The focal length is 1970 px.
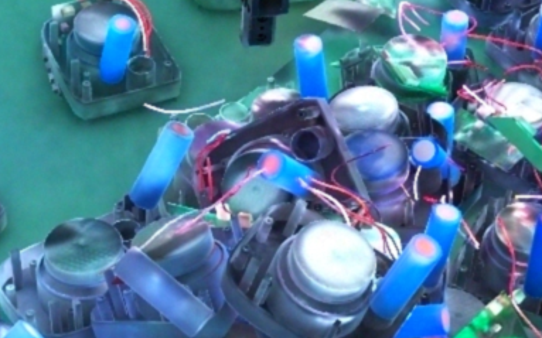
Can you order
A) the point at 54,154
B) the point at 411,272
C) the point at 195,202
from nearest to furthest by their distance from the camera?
the point at 411,272, the point at 195,202, the point at 54,154

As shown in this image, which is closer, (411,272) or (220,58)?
(411,272)

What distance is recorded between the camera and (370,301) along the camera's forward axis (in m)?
1.192

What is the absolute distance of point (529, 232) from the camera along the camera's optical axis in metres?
1.422

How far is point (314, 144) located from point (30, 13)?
1.332 ft

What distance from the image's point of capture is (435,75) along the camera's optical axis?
1.548 m

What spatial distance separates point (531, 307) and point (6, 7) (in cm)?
52.9

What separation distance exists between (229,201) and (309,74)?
0.503 feet

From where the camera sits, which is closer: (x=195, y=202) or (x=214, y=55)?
(x=195, y=202)

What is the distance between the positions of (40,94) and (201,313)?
0.461 m

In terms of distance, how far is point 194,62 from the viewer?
1615 millimetres

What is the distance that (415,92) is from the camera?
1.555m

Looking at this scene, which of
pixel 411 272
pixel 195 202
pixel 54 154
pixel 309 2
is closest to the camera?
pixel 411 272

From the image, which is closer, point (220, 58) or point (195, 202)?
point (195, 202)

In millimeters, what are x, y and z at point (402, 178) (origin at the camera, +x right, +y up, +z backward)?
(91, -7, -1365)

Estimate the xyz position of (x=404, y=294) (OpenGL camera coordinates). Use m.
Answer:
(0.079, -0.075, -1.171)

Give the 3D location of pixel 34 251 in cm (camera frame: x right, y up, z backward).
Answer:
(-16.1, -5.6, -134.8)

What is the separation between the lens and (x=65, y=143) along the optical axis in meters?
1.539

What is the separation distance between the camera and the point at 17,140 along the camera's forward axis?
1539 mm

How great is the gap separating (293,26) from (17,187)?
293 mm

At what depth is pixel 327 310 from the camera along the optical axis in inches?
46.68

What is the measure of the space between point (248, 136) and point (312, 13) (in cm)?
28.5

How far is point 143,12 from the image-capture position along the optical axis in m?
1.659
